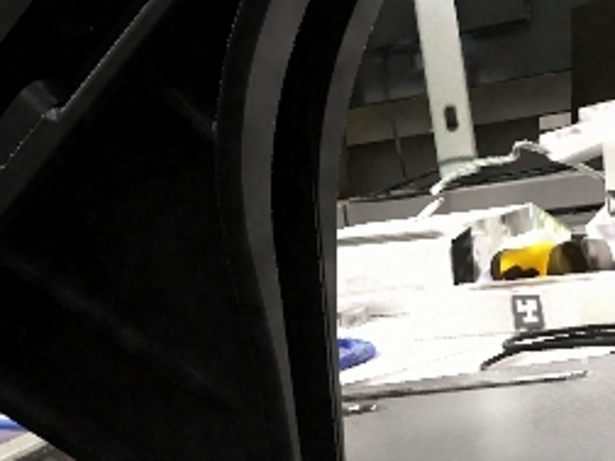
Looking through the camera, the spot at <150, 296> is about 230mm away.
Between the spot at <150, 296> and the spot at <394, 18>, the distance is 2007mm.
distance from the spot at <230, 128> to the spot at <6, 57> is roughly 51mm
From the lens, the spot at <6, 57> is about 234mm away.
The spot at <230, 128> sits 206mm from the camera.
